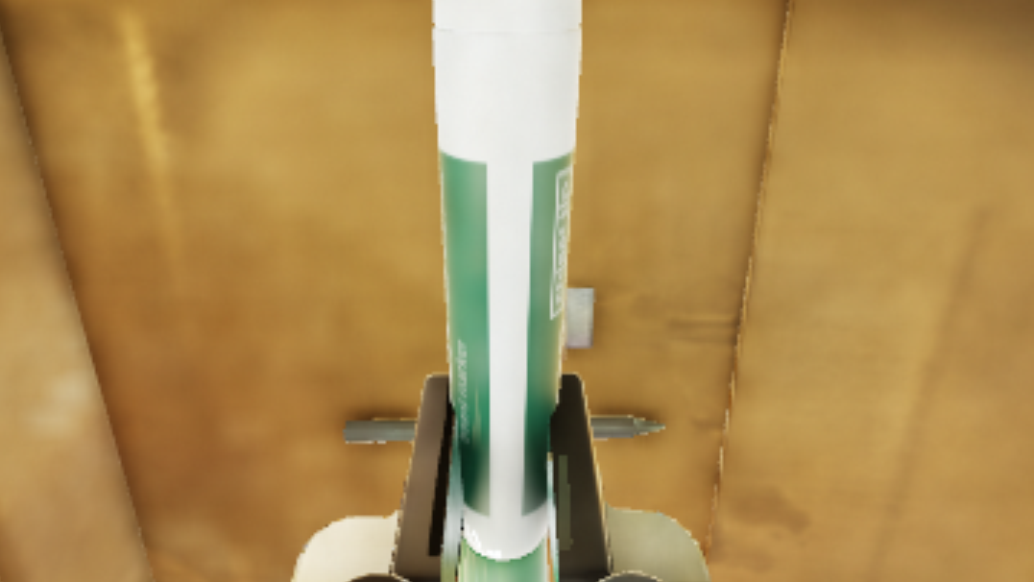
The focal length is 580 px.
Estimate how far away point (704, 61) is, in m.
0.213
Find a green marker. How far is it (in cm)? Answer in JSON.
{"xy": [505, 79], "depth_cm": 6.4}
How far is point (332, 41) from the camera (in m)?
0.212
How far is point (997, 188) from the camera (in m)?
0.220
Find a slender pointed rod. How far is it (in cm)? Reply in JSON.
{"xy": [367, 430], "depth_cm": 25.7}
